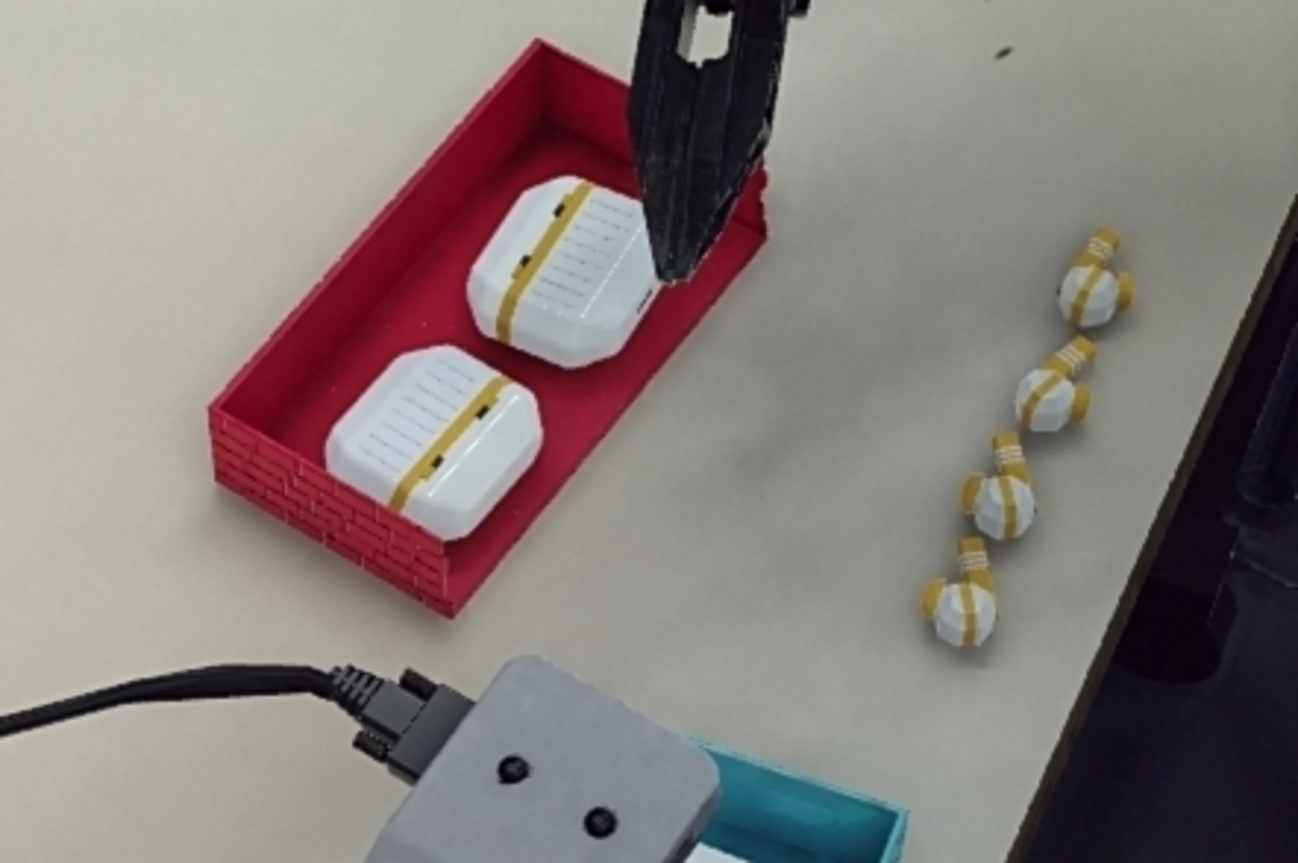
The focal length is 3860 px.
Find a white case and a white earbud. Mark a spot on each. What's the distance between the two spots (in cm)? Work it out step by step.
White case: pixel (571, 250), depth: about 99.7 cm
White earbud: pixel (1002, 503), depth: about 95.7 cm
Gap in the image plane: about 12.2 cm
Depth gap = 99.7 - 95.7 = 4.0 cm
Distance = sqrt(gap in the image plane^2 + depth gap^2) = sqrt(12.2^2 + 4.0^2) = 12.8 cm
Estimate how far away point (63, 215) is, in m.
1.046
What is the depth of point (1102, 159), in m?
1.029
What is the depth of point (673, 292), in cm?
101.4
